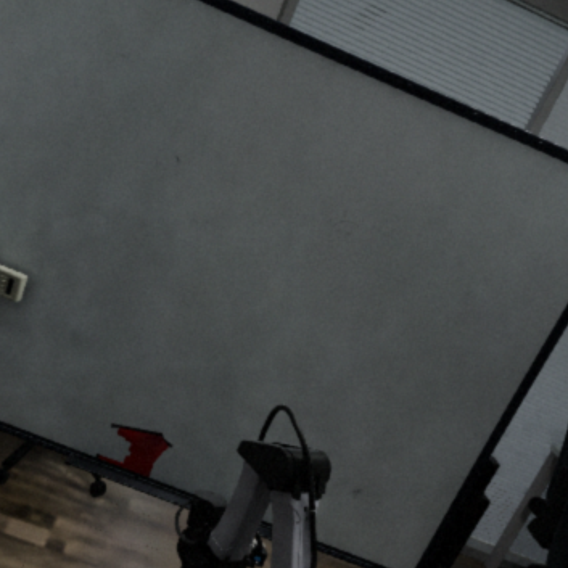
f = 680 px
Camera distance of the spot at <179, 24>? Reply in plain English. 1.18m from the camera.
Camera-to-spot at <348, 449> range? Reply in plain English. About 1.35m from the camera.
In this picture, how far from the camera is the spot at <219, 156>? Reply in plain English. It's about 1.23m away.
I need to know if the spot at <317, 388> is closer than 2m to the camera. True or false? True
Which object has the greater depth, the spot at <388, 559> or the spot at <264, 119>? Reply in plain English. The spot at <388, 559>, by depth.
